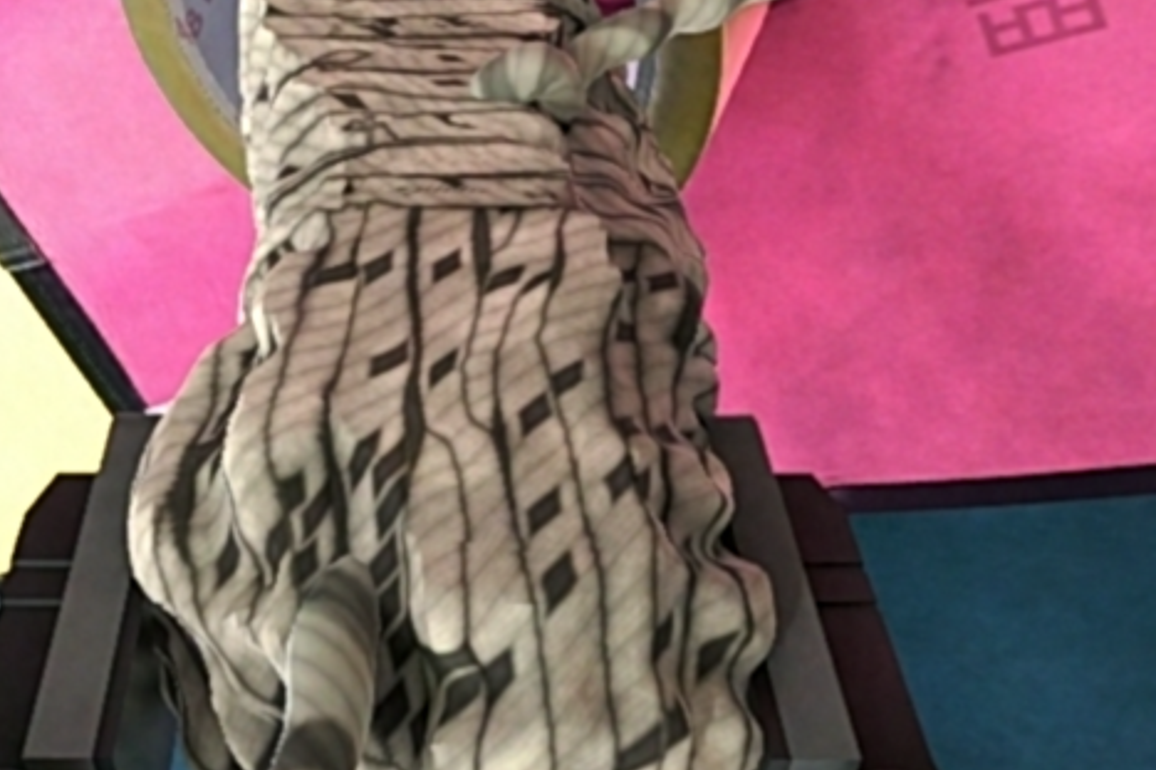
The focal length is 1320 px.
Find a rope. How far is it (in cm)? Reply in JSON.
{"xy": [397, 620], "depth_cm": 9.6}
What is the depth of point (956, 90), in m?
0.227
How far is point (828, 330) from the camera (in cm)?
26.6
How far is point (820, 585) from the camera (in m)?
0.113
